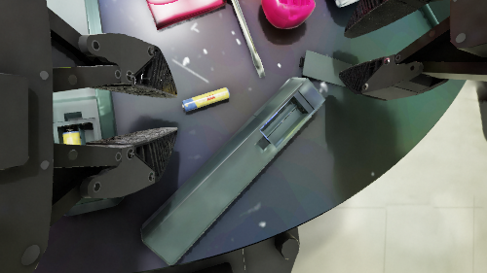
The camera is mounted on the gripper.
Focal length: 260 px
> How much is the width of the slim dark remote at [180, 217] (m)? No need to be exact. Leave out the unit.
0.04
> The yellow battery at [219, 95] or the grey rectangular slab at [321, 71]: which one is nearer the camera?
yellow battery
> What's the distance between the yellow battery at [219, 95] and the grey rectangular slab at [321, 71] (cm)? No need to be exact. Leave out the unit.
12
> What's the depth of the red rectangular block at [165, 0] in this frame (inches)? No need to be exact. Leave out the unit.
9
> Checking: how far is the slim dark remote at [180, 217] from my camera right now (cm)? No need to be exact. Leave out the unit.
22
